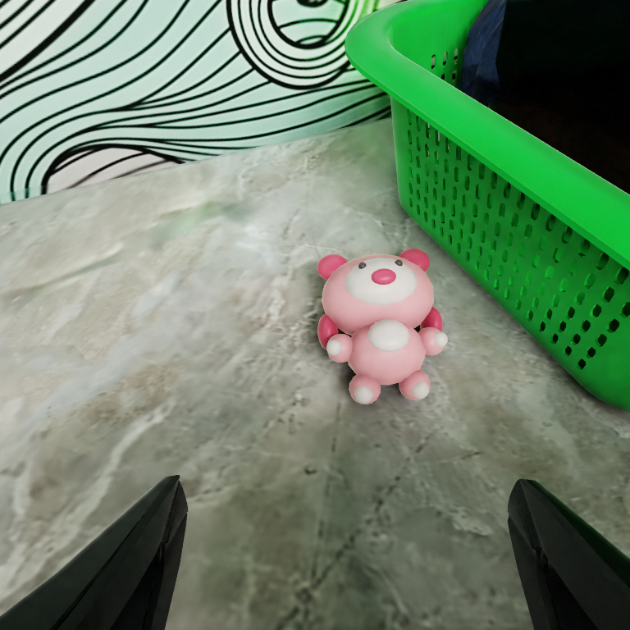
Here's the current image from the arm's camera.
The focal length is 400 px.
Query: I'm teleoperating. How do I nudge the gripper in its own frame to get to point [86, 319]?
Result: Move 13.8 centimetres left, 1.8 centimetres down and 12.0 centimetres forward.
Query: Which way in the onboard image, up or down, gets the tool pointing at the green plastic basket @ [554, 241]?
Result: Up, in the camera frame.
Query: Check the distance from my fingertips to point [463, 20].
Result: 25.8 centimetres, roughly.
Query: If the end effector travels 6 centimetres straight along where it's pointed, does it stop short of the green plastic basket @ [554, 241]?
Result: Yes.
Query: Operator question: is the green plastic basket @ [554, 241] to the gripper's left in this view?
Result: No.
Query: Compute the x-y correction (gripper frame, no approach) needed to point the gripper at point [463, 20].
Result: To center point [463, 20] on the tool axis, the gripper moves 6.5 centimetres right and 12.5 centimetres up.
